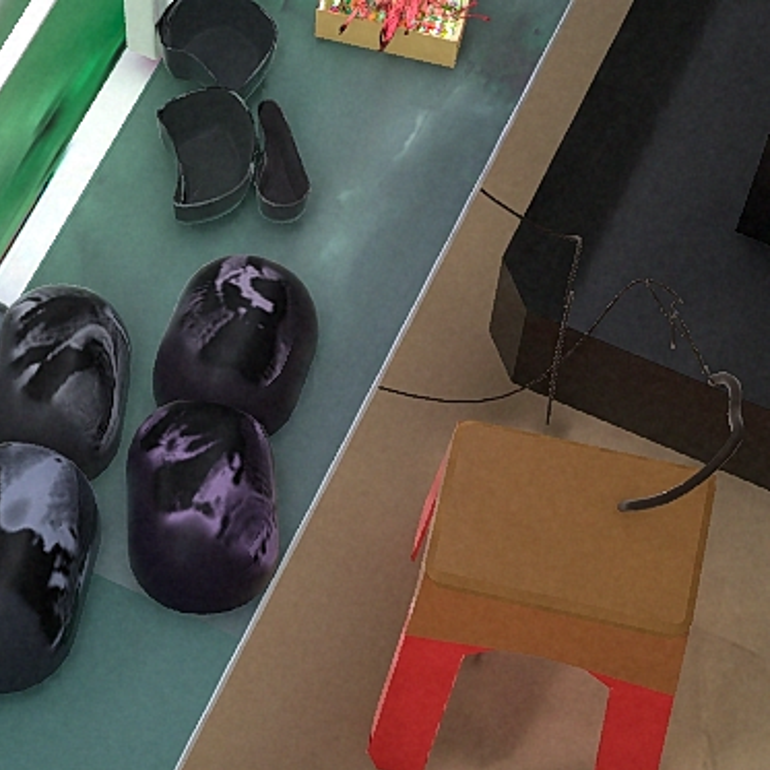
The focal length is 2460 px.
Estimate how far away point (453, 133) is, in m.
2.799
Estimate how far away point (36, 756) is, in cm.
249.1
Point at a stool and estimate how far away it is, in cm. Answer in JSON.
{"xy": [618, 576], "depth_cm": 283.0}
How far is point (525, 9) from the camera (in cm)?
287.0
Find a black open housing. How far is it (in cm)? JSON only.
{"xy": [228, 143], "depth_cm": 280.2}
